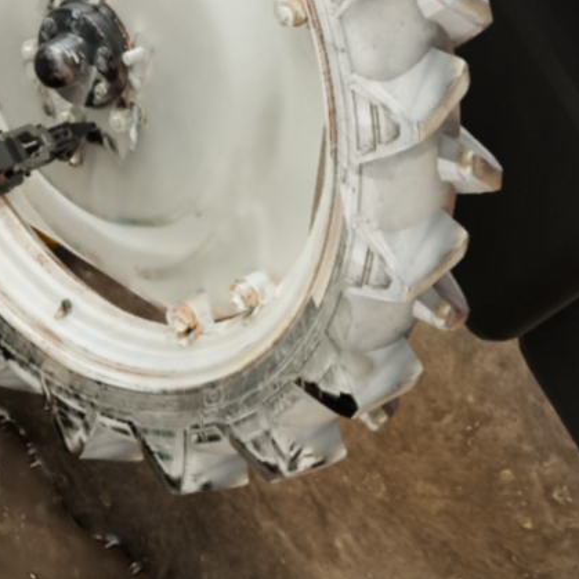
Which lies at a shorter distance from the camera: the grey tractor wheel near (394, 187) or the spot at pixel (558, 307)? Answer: The grey tractor wheel near (394, 187) is the nearer one.
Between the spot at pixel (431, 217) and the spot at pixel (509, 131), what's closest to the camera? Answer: Pretty sure it's the spot at pixel (431, 217).
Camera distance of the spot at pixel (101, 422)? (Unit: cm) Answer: The depth is 255cm.
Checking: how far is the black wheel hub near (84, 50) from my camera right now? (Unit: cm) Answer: Around 238cm.
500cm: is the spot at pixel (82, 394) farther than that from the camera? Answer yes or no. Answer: no
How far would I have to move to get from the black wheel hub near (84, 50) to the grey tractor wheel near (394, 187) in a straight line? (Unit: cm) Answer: Roughly 37cm.
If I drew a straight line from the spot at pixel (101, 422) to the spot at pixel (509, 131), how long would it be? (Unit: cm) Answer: 50cm or so.
